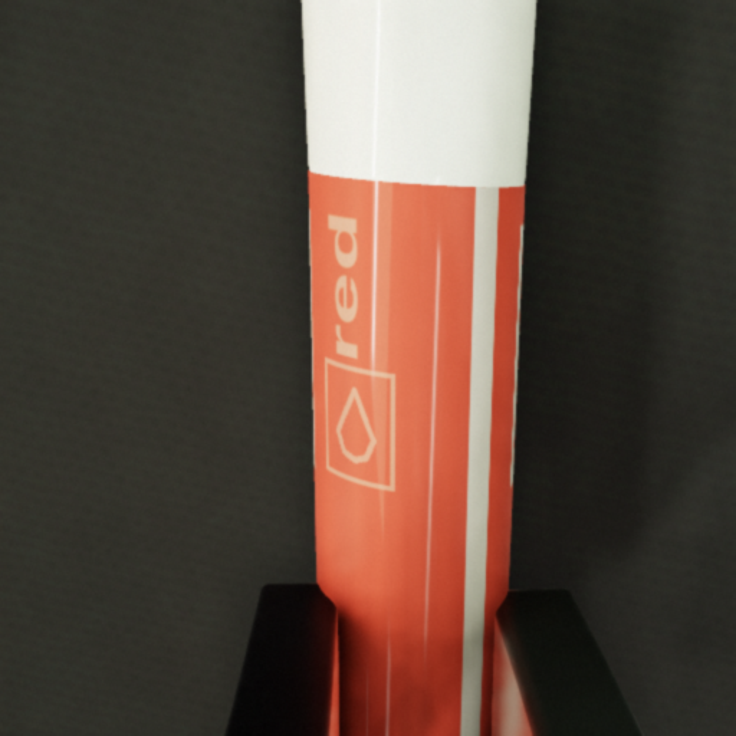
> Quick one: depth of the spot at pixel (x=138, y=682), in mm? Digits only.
102
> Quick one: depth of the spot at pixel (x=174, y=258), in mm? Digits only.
88
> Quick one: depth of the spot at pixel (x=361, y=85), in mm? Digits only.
61
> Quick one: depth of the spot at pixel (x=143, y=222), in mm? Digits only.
88
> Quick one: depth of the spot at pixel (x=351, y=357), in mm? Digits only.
66
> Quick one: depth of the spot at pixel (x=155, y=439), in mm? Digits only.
94
